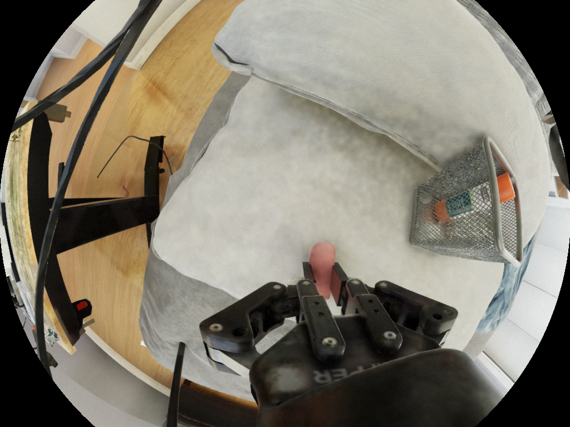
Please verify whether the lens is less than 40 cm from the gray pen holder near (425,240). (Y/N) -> Y
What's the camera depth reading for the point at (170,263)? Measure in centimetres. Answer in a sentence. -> I'd say 21.3 cm.
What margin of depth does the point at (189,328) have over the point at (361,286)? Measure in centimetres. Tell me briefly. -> 28.7 cm farther.
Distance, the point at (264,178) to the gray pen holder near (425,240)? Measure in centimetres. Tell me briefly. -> Just about 16.7 cm.
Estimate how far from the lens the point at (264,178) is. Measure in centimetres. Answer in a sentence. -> I'd estimate 18.2 cm.
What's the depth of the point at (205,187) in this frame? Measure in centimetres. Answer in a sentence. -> I'd say 19.0 cm.
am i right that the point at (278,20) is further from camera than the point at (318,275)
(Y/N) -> N
